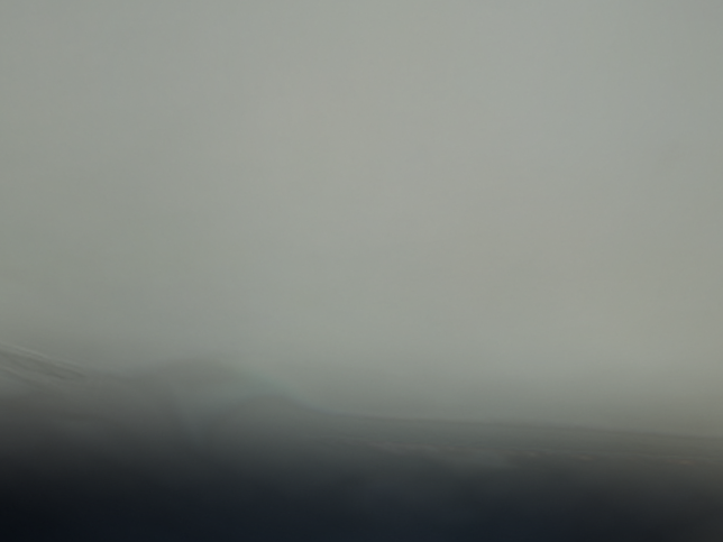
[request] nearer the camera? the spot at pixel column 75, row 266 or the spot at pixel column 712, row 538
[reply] the spot at pixel column 75, row 266
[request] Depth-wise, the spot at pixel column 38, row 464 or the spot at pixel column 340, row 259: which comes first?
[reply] the spot at pixel column 340, row 259
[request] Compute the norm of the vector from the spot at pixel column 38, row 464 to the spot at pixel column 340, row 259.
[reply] 19.8 centimetres
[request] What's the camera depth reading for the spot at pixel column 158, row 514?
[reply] 43.2 centimetres
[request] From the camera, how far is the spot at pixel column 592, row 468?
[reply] 38.2 centimetres
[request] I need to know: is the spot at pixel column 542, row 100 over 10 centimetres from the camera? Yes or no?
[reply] yes
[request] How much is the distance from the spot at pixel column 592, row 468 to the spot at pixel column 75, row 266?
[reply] 22.9 centimetres
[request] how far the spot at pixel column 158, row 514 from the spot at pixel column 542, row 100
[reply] 28.9 centimetres
